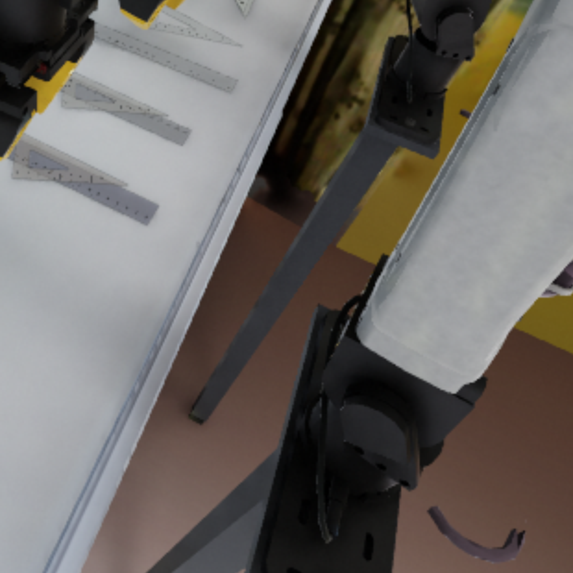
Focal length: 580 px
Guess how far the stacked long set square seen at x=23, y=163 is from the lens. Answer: 19.4 in
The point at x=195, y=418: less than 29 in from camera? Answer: no
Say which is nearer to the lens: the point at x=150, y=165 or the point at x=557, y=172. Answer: the point at x=557, y=172
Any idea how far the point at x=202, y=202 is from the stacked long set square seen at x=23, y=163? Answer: 6.9 in
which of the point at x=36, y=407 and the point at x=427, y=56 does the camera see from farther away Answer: the point at x=427, y=56
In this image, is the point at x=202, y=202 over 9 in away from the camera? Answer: yes
